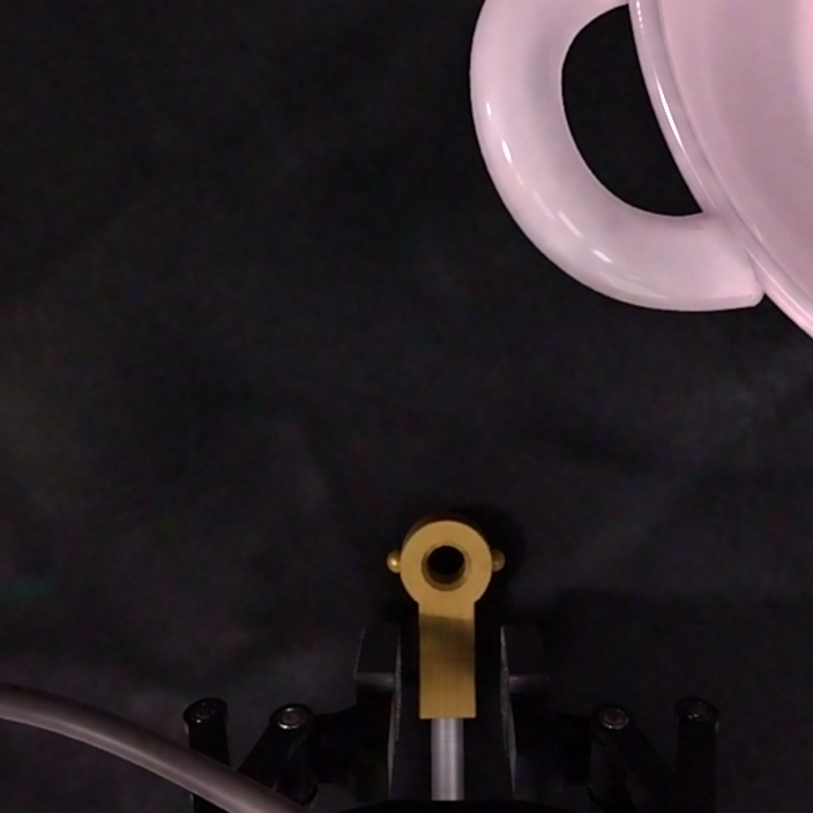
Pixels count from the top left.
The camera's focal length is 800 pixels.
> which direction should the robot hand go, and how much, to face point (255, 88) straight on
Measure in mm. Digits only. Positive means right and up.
-43, 118
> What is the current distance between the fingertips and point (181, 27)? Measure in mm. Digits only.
150
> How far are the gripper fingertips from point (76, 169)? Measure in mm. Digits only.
135
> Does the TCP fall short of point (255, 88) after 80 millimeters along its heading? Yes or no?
no
